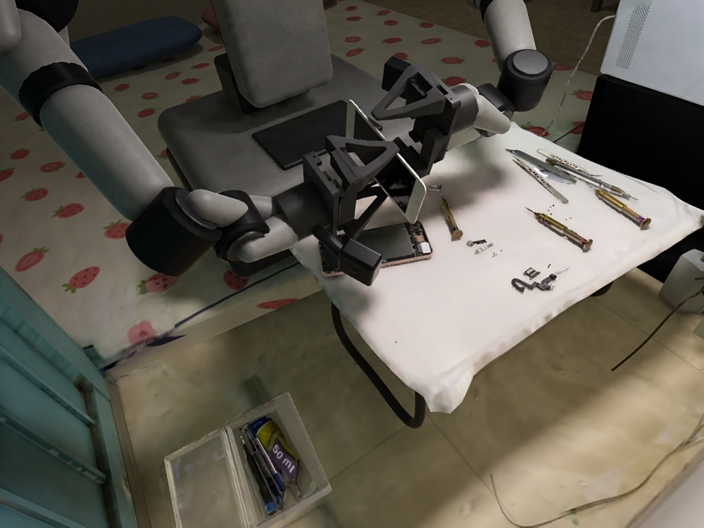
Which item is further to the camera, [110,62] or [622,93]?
[110,62]

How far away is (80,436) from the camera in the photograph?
629mm

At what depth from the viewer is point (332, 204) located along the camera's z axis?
1.477 feet

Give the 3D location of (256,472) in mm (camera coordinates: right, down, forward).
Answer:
(-144, 316, 659)

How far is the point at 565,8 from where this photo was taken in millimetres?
1903

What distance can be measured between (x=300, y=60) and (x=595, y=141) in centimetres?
56.2

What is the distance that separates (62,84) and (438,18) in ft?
6.616

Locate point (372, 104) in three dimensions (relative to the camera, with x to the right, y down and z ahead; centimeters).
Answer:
(4.1, -31.2, 85.1)

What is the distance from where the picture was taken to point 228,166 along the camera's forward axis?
29.68 inches

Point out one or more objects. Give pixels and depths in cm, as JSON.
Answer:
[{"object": "clear plastic box", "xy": [210, 489], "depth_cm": 66.3}, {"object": "opened phone housing", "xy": [424, 236], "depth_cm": 64.8}, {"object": "brass screwdriver", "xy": [559, 227], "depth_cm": 61.5}, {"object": "glue tube", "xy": [285, 461], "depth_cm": 66.4}]

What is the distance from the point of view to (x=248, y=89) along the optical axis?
2.474ft

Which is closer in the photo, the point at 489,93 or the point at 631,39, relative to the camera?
the point at 489,93

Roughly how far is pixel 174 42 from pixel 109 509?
1701mm

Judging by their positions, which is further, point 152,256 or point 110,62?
point 110,62

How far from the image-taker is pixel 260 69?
731 mm

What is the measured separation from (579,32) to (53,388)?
6.626 ft

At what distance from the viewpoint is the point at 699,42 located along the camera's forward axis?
1.994ft

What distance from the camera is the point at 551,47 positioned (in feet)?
5.367
